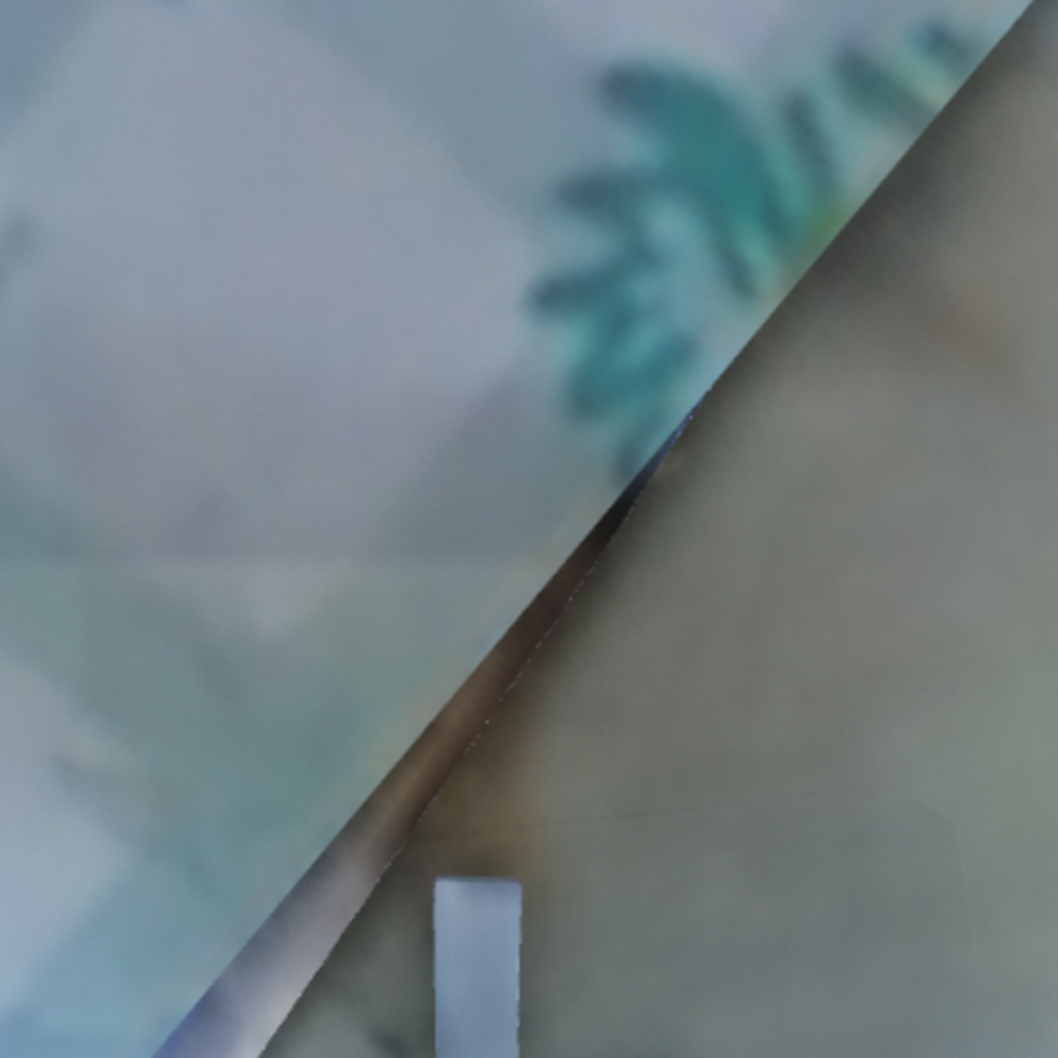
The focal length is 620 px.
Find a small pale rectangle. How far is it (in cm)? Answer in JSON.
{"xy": [487, 1014], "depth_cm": 9.0}
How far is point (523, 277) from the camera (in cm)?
7.2
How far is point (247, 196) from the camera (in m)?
0.07
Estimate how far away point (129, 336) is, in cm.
7.3
